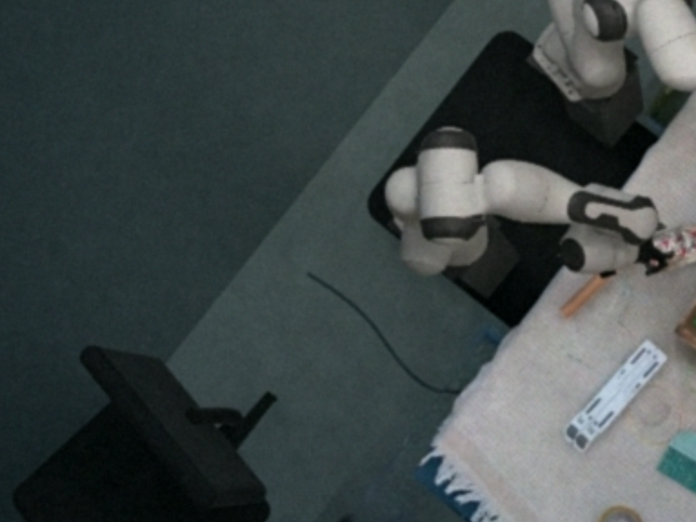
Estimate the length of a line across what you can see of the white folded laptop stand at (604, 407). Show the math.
True size ≈ 27.7 cm
Endpoints: (572, 442), (658, 349)
Apparent size = √((658 − 572)² + (442 − 349)²) = 127 px
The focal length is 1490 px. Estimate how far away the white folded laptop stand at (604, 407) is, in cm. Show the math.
Distance = focal length × true size ÷ apparent size = 1490 × 27.7 ÷ 127 = 325.0 cm
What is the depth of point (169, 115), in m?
4.326
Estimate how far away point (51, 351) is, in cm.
419.6
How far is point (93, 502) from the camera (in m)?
3.591
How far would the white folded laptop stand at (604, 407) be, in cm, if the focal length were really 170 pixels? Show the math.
Distance = focal length × true size ÷ apparent size = 170 × 27.7 ÷ 127 = 37.1 cm
